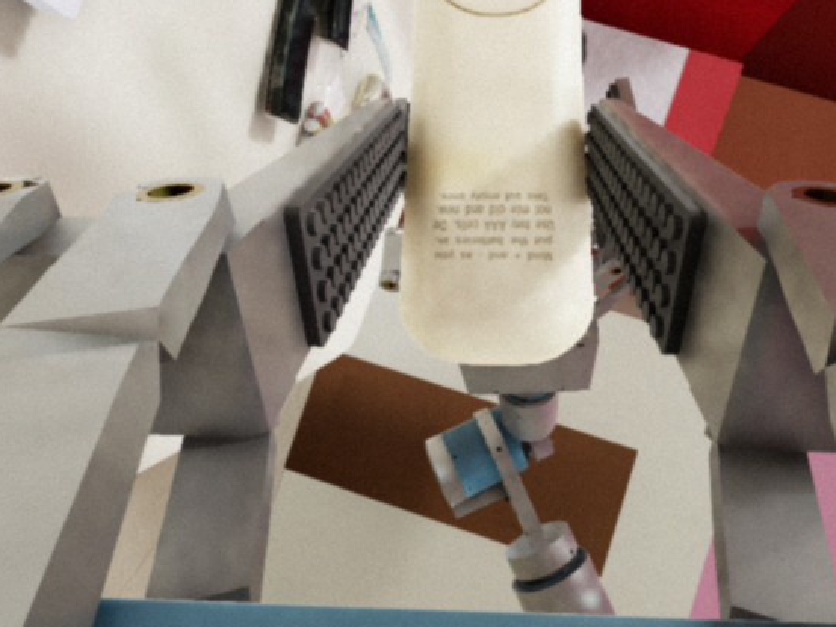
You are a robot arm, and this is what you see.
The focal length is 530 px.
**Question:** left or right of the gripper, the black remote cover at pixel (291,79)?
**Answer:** left

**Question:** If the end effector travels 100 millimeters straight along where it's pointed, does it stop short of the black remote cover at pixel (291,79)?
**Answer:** yes

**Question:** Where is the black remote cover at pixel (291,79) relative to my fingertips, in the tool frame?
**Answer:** 141 millimeters to the left, 17 millimeters down, 251 millimeters forward

